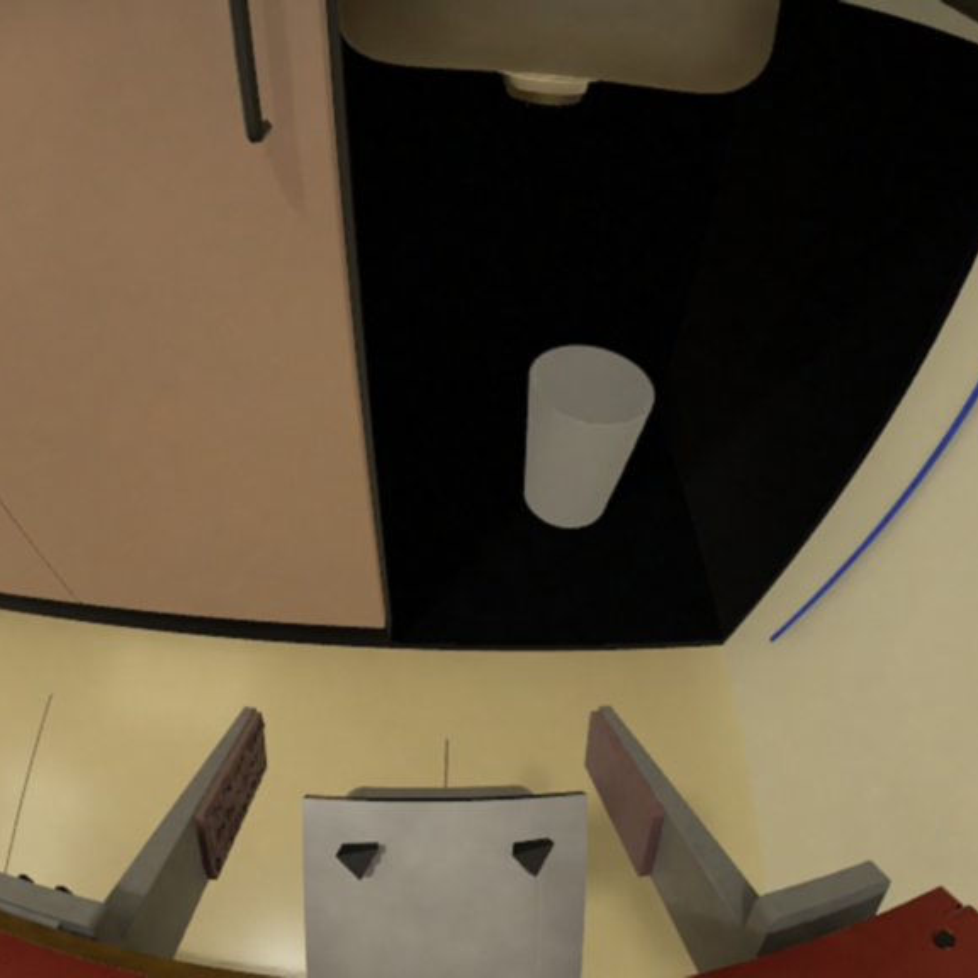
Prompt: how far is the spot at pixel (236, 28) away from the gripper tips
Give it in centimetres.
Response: 33.0

